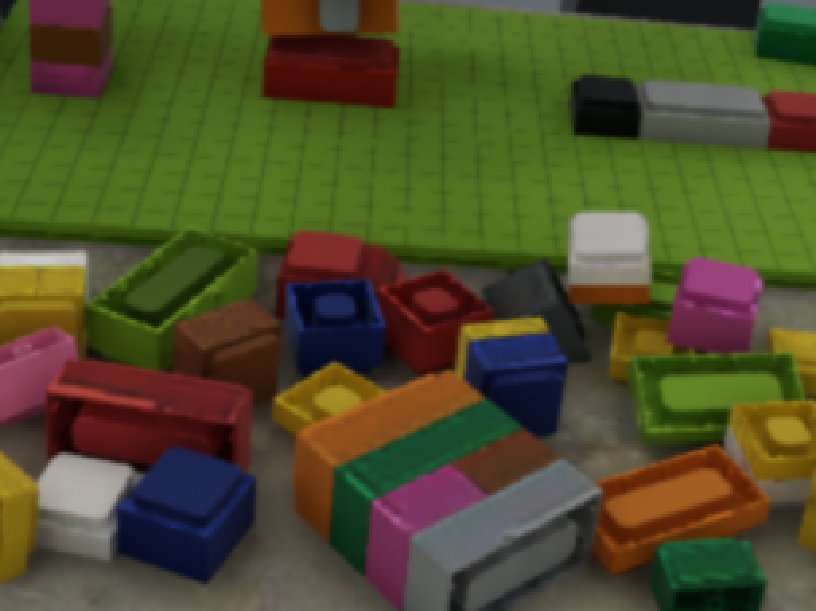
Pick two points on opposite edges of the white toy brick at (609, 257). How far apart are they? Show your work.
Real size ≈ 3.6 cm
Edge pixels: (609, 213), (609, 304)
Size in the image = 304 - 213 = 91 px
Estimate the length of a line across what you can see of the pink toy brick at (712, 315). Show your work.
Real size ≈ 3.6 cm
Edge pixels: (705, 352), (724, 263)
Size in the image = sqrt((724 - 705)^2 + (352 - 263)^2) = 91 px
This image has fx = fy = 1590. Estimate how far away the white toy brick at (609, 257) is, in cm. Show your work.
Distance = focal length * real size / size in the image = 1590 * 3.6 / 91 = 62.9 cm
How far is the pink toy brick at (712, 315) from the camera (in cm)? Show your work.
Distance = focal length * real size / size in the image = 1590 * 3.6 / 91 = 62.9 cm
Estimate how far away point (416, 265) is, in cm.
67.0
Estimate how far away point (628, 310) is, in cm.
63.7
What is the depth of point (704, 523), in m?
0.527
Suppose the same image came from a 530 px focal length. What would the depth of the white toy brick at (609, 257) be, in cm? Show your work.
Distance = focal length * real size / size in the image = 530 * 3.6 / 91 = 21.0 cm
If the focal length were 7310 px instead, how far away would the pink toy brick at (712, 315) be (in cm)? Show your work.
Distance = focal length * real size / size in the image = 7310 * 3.6 / 91 = 289.2 cm
